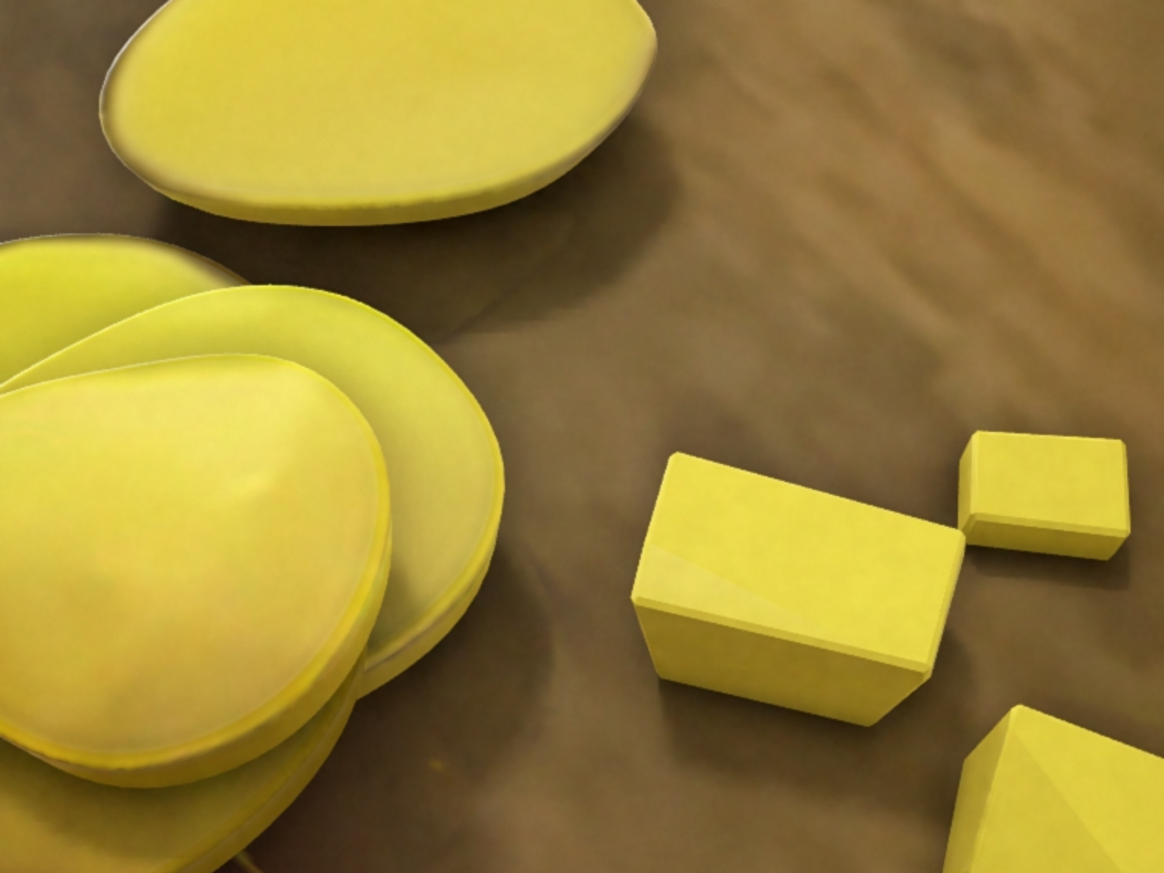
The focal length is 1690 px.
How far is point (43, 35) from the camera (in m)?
0.20
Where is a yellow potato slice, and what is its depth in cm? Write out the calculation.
Pixel: (365, 6)
Edges: (111, 67), (654, 67)
Size in pixels = 654 − 111 = 543 px
True size ≈ 5.9 cm
Distance from the camera = focal length × true size ÷ size in pixels = 1690 × 5.9 ÷ 543 = 18.4 cm
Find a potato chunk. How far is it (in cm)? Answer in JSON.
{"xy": [1059, 860], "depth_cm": 15.0}
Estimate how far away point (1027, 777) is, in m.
0.15
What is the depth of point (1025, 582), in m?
0.18
